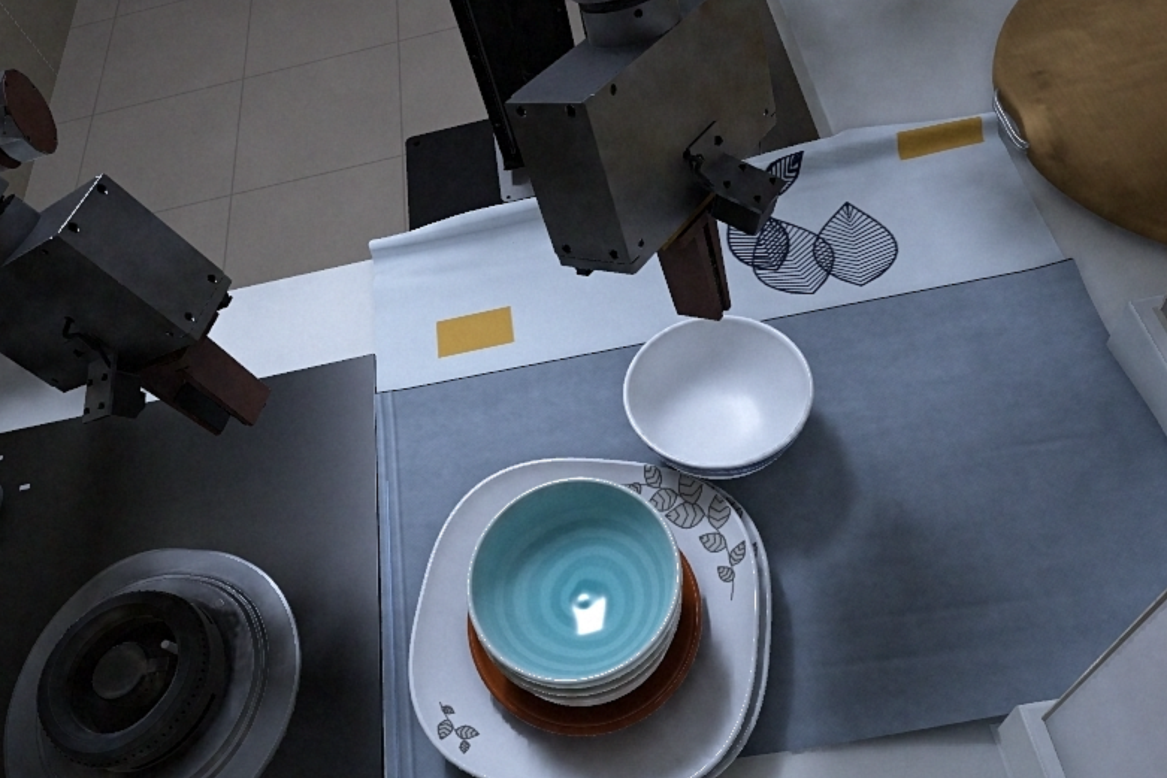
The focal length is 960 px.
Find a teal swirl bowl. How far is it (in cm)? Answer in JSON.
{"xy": [549, 608], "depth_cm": 55.3}
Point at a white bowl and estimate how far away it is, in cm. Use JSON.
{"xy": [689, 408], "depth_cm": 65.9}
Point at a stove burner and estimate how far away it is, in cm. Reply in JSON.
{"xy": [190, 635], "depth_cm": 60.2}
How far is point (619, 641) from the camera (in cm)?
53.0
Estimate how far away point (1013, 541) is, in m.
0.582
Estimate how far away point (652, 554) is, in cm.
54.5
